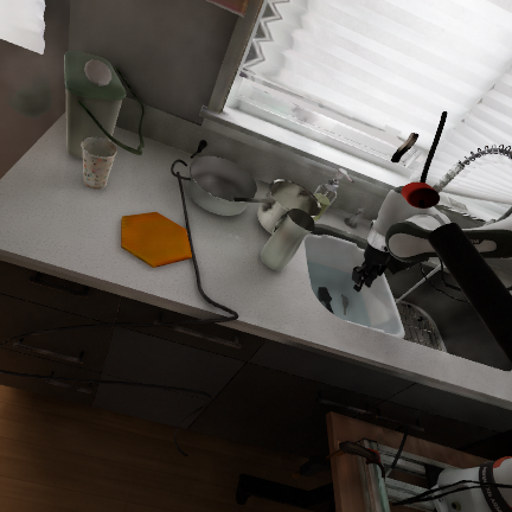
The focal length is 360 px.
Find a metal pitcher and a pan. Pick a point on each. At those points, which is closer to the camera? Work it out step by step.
Metal pitcher: pixel (277, 249), depth ≈ 94.1 cm
Pan: pixel (205, 172), depth ≈ 118.4 cm
Compare the depths: 94.1 < 118.4
Closer to the camera: metal pitcher
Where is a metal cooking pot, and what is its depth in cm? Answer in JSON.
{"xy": [286, 193], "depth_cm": 115.1}
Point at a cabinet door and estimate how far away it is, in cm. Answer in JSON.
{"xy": [286, 411], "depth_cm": 120.0}
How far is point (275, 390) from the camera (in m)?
1.101
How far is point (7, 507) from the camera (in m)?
1.172
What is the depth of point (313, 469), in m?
0.937
